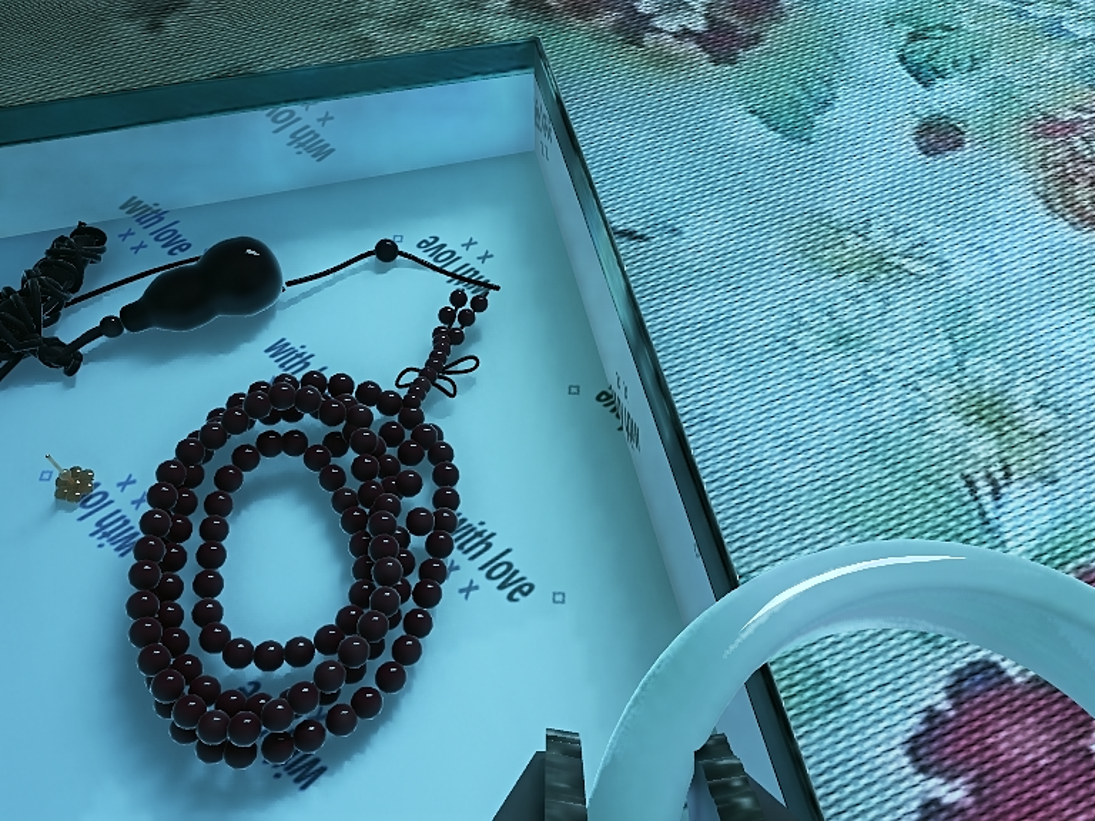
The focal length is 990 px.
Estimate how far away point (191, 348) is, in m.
0.22
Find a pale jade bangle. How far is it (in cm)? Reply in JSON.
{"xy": [715, 663], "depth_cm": 8.9}
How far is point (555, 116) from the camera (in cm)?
22.2
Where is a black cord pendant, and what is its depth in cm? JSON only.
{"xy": [244, 290], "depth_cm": 21.7}
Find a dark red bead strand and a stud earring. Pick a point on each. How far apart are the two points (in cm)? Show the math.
Dark red bead strand: pixel (388, 560), depth ≈ 18.3 cm
Stud earring: pixel (80, 483), depth ≈ 20.2 cm
Difference in the image plane ≈ 6.7 cm
Depth difference = 20.2 - 18.3 = 1.9 cm
Total distance = √(difference in the image plane² + depth difference²) = √(6.7² + 1.9²) = 7.0 cm
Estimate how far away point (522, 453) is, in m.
0.21
